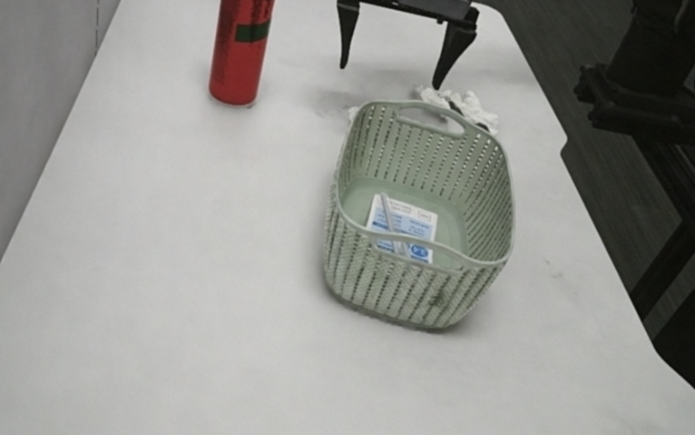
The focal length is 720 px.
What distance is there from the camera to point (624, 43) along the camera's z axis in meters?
0.984

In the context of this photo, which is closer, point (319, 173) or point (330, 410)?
point (330, 410)

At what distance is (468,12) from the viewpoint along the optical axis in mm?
754

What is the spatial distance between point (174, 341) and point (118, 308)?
0.175 ft

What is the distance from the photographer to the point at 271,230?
26.19 inches

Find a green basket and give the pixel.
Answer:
(483, 256)

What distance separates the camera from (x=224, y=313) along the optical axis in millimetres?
574

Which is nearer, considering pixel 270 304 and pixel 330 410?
pixel 330 410

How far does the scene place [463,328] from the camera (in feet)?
2.075

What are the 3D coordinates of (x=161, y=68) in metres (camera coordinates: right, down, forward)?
(-0.218, -0.175, 0.833)

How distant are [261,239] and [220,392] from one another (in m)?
0.173

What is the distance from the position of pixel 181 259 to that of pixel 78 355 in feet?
0.421

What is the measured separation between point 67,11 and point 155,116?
148mm

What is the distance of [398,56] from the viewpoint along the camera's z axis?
101.1 centimetres

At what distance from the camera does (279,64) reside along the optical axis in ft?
2.989

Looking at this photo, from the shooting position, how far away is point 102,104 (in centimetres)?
74.8

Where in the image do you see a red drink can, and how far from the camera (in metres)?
(227, 82), 0.780 metres

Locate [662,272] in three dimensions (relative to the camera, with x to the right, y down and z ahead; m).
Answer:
(0.502, 0.088, 1.183)

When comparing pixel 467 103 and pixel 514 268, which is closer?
pixel 514 268

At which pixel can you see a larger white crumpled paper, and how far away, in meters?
(470, 107), 0.909 meters
